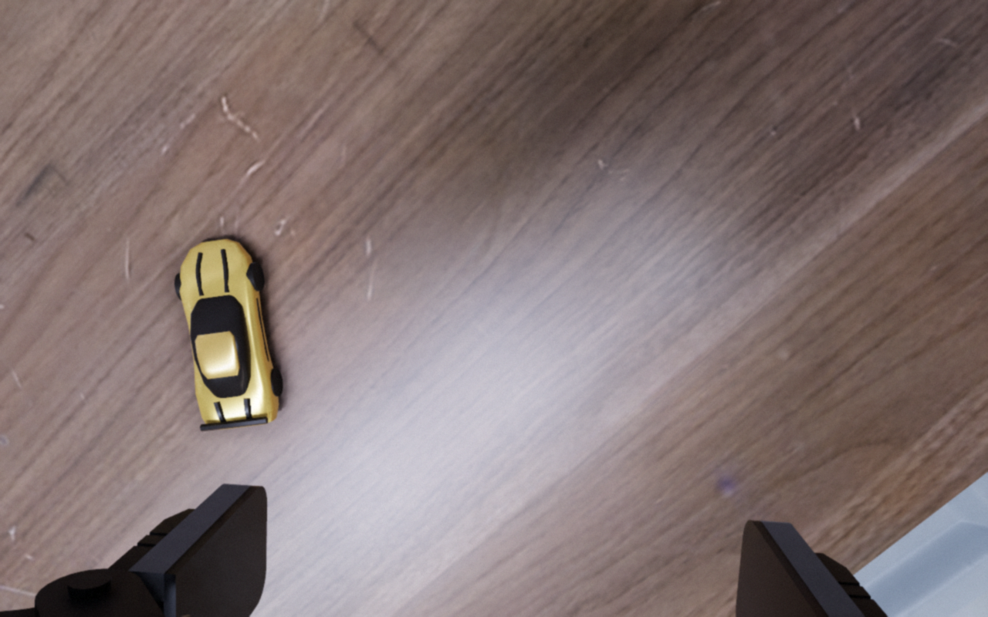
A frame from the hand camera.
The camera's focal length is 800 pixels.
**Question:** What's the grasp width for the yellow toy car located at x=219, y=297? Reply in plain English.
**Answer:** The yellow toy car located at x=219, y=297 is approximately 2.7 centimetres in width.

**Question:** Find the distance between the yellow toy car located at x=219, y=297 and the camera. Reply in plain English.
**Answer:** The distance between the camera and the yellow toy car located at x=219, y=297 comes out to 30.2 centimetres.

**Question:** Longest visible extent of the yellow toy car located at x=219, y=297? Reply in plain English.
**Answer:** In real life, the yellow toy car located at x=219, y=297 is about 7.2 centimetres long.

